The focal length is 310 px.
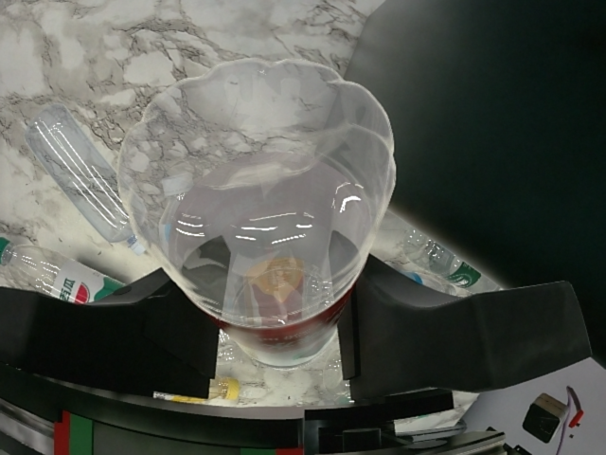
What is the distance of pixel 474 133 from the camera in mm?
101

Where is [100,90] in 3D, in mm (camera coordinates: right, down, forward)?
(-215, -146, 255)

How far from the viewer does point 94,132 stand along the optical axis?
0.266 m

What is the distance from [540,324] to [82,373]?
7.5 centimetres

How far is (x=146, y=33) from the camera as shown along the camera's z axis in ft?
0.824

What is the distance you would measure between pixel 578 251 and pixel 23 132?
1.460 ft

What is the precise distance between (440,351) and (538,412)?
31.7cm

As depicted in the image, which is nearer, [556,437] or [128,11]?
[128,11]

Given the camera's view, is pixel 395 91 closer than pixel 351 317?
No

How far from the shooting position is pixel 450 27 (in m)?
0.129

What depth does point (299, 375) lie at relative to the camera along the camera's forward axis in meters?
0.423

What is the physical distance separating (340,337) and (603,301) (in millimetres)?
98

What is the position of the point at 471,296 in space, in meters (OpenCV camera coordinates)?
(0.021, 0.009, 0.034)

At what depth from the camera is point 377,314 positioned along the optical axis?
7.6 cm

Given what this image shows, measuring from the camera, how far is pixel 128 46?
9.84 inches

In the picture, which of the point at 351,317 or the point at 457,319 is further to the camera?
the point at 351,317

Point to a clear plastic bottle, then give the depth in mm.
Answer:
[277, 253], 47 mm

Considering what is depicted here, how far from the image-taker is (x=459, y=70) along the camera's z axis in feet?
0.381
